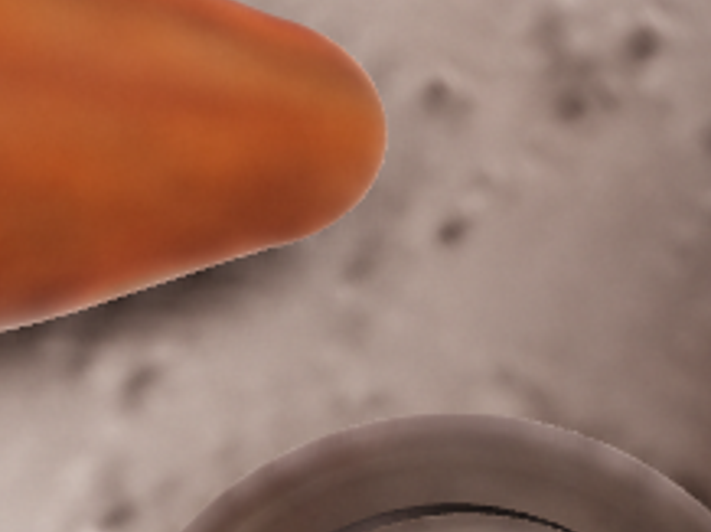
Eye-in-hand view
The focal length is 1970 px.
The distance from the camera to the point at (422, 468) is 142 millimetres.
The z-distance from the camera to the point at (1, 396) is 151 millimetres.
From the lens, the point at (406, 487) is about 141 millimetres away.
